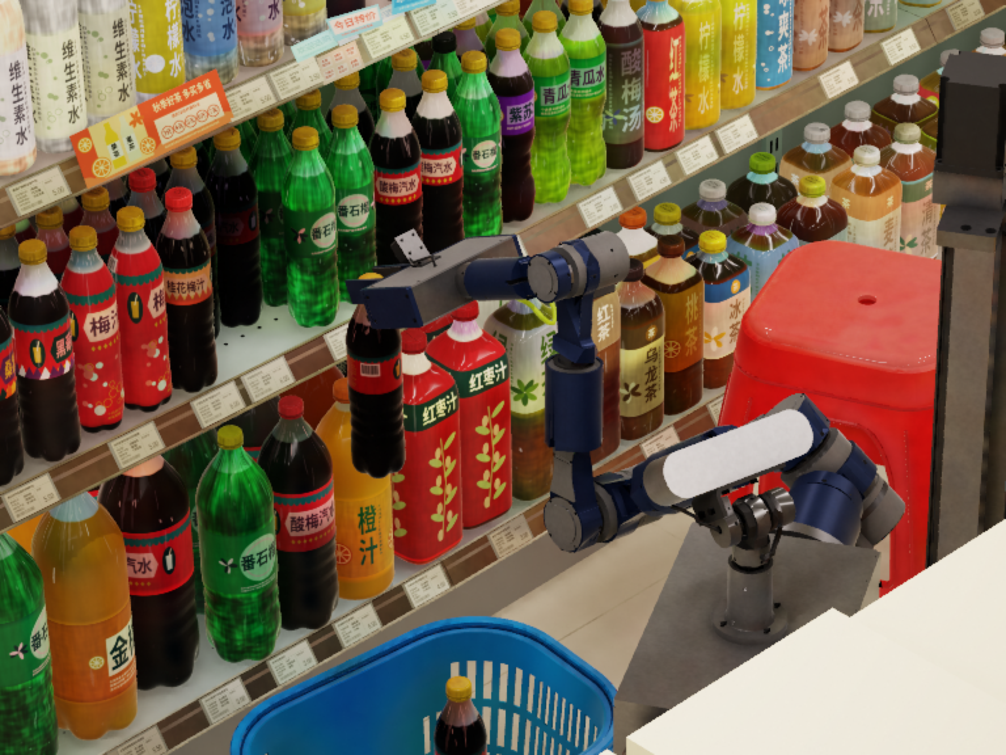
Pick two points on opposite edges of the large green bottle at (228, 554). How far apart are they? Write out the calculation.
Physical size ≈ 8.7 cm
Endpoints: (200, 557), (276, 551)
Size in the image = sqrt((276 - 200)^2 + (557 - 551)^2) = 76 px
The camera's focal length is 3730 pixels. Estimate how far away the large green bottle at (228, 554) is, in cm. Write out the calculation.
Distance = focal length * physical size / size in the image = 3730 * 8.7 / 76 = 427.0 cm
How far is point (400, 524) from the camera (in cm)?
451.1
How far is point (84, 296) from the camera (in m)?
3.964
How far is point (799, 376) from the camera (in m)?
4.402
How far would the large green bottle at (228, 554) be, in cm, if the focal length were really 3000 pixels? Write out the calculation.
Distance = focal length * physical size / size in the image = 3000 * 8.7 / 76 = 343.4 cm
